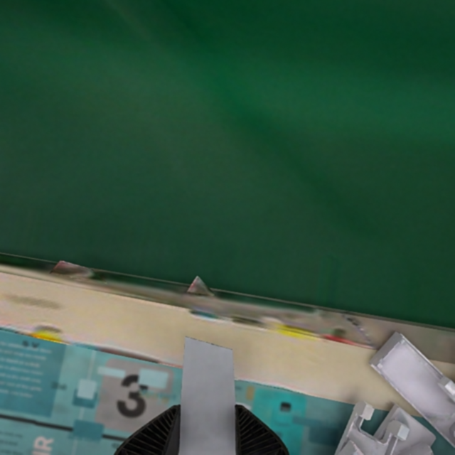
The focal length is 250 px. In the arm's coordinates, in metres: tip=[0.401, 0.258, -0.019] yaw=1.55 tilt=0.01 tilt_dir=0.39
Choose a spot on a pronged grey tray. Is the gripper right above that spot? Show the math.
Pronged grey tray: pixel (355, 421)
Spot straight below the gripper: (213, 376)
Error right in the picture ≈ 0.116 m
Error up in the picture ≈ -0.028 m
Picture right, in the arm's axes = (cos(yaw), sin(yaw)) = (cos(1.55), sin(1.55)) = (0.021, 1.000)
Picture up, in the arm's axes = (-sin(yaw), cos(yaw)) = (-1.000, 0.021)
Move = error right × picture right + error up × picture up = 0.116 × (0.021, 1.000) + (-0.028) × (-1.000, 0.021) = (0.030, 0.115) m
Goal = tip + move = (0.401, 0.258) + (0.030, 0.115) = (0.431, 0.373) m
Length of the move = √(0.030² + 0.115²) = 0.119 m
Lined up (within 0.02 m)? 0.119 ≥ 0.02, so no
